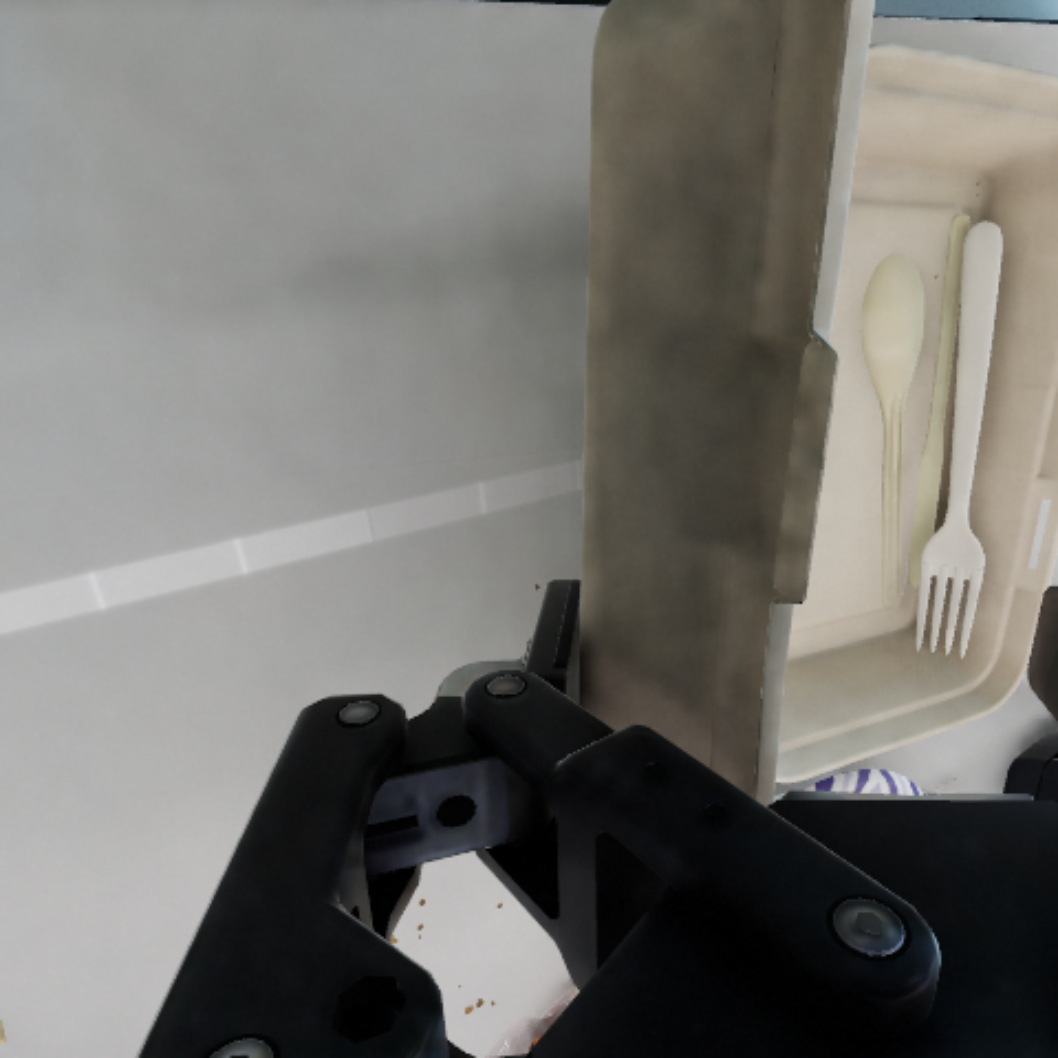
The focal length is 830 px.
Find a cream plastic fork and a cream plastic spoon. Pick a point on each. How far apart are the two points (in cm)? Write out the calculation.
Cream plastic fork: pixel (942, 558), depth ≈ 34.8 cm
Cream plastic spoon: pixel (893, 360), depth ≈ 31.2 cm
Offset in the image plane ≈ 8.3 cm
Depth offset = 34.8 - 31.2 = 3.6 cm
Distance = √(offset in the image plane² + depth offset²) = √(8.3² + 3.6²) = 9.0 cm
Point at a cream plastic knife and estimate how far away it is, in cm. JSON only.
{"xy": [920, 519], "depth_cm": 35.7}
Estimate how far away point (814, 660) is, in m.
0.35
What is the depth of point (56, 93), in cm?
17.7
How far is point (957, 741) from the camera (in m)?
0.43
